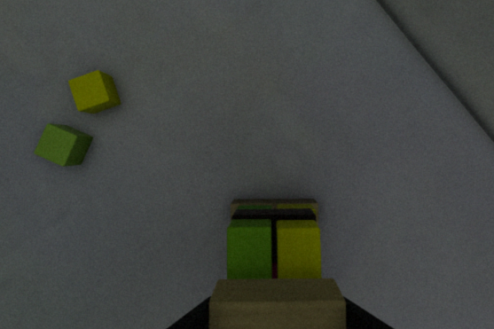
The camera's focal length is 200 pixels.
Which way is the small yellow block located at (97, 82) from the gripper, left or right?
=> left
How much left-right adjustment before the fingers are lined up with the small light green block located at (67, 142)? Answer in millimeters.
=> left by 171 mm
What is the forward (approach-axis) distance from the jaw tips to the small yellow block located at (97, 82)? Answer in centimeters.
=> 7.2 cm
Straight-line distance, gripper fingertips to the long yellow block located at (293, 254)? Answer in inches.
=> 1.2 in
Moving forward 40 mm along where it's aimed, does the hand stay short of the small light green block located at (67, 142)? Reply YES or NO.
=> YES
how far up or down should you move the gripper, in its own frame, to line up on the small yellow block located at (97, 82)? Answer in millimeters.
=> up by 130 mm
